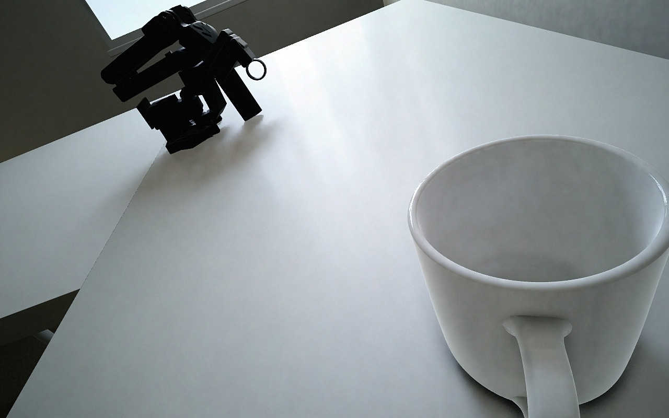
Let me know the depth of the surface at (126, 182). [meters] Roughly is fine. Answer in JSON.
=> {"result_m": 0.54}
Given 0.08 metres, is the white mug at (557, 234) nearer the camera than that? Answer in JSON.
=> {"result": false}
What is the direct line distance between the white mug at (557, 234) and the surface at (164, 74)? [meters] Roughly is fine. Answer in JSON.
=> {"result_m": 0.54}
How far is the surface at (164, 74) from where the picture was taken? [meters] Roughly is fine. Answer in JSON.
=> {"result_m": 0.52}
Estimate the distance from the camera to the surface at (274, 365). [meters] Roughly is fine. Answer in JSON.
=> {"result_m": 0.21}
For this image, determine the depth of the surface at (589, 356). [meters] Roughly is fine. Answer in JSON.
=> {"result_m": 0.12}
Is the distance from the camera to the surface at (196, 39) greater than the distance to the surface at (517, 210)? Answer in JSON.
=> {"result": true}
How far does the surface at (616, 219) lie from the point of view of this shot? [meters] Roughly is fine. Answer in JSON.
=> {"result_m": 0.14}
